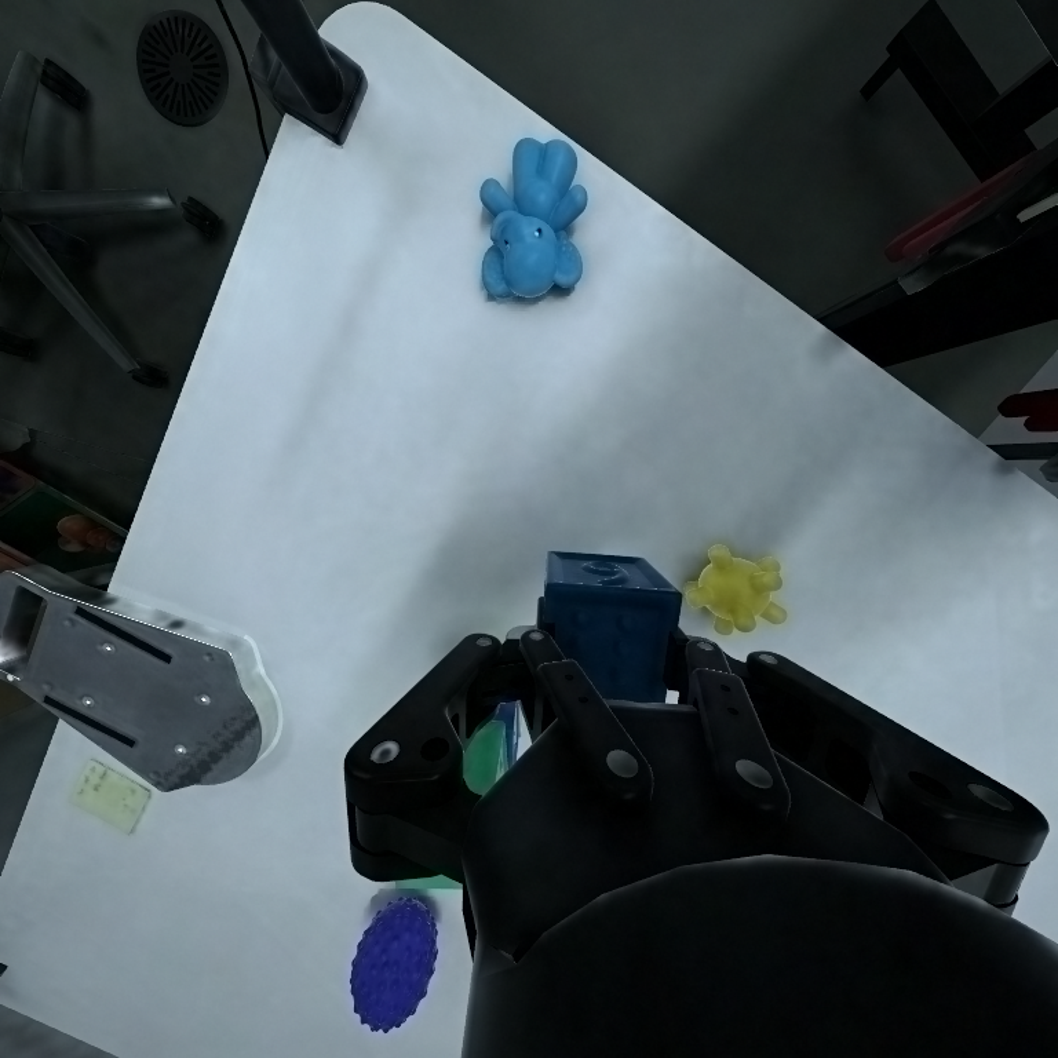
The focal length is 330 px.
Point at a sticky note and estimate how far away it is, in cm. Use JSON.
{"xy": [99, 795], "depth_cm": 37.1}
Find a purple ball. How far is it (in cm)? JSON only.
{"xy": [397, 933], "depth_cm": 33.5}
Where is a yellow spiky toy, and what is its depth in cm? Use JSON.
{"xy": [737, 595], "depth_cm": 24.3}
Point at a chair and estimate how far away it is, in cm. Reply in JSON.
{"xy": [29, 239], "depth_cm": 70.9}
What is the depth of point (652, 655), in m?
0.136
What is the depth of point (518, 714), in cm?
26.5
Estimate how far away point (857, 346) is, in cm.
39.1
